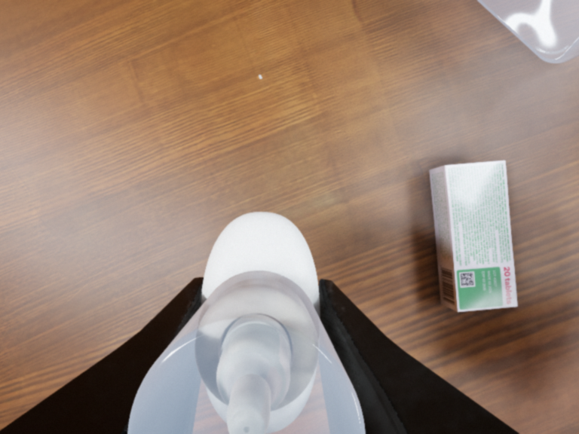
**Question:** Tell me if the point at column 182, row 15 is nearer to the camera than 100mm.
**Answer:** no

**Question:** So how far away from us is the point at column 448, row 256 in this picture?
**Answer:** approximately 264mm

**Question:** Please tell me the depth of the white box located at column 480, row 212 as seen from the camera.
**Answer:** approximately 260mm

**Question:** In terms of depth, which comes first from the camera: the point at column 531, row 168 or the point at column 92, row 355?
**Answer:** the point at column 92, row 355

